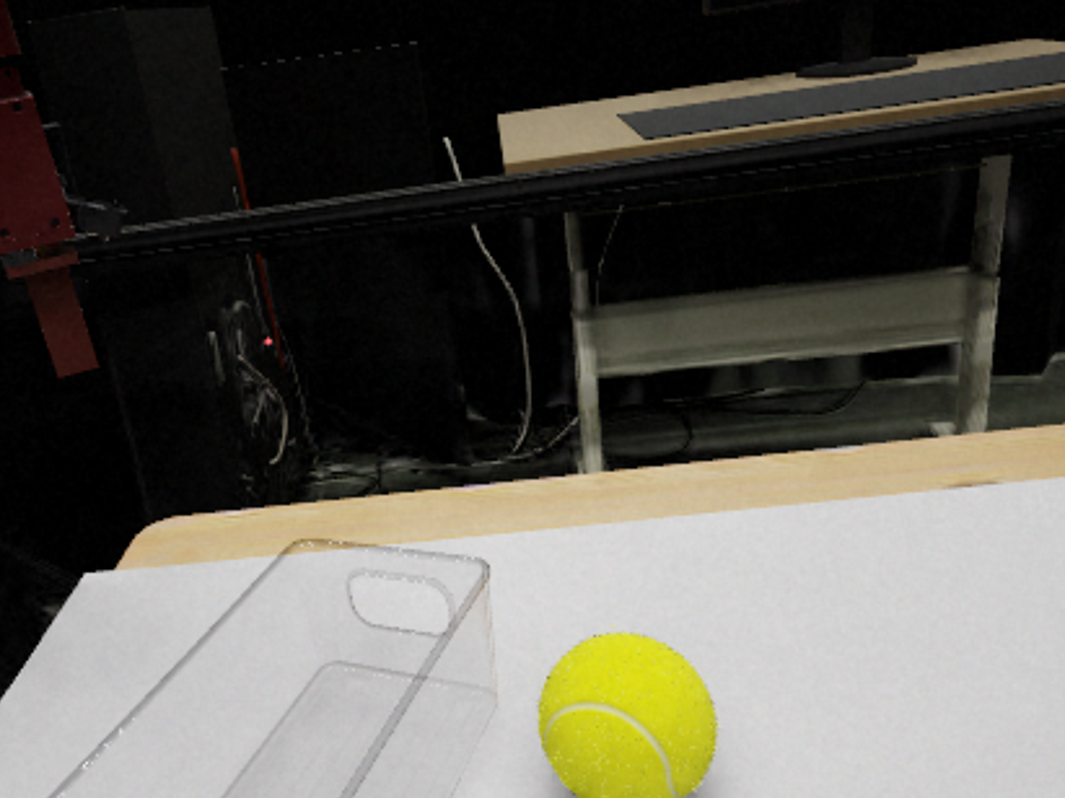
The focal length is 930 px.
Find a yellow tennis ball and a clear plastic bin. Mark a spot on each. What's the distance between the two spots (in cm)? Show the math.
Yellow tennis ball: pixel (612, 760), depth ≈ 32.2 cm
Clear plastic bin: pixel (255, 768), depth ≈ 39.8 cm
Difference in the image plane ≈ 14.1 cm
Depth difference = 39.8 - 32.2 = 7.6 cm
Straight-line distance = √(difference in the image plane² + depth difference²) = √(14.1² + 7.6²) = 16.0 cm
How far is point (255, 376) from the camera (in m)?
1.88
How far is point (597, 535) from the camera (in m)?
0.54
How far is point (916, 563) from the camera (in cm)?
47.0
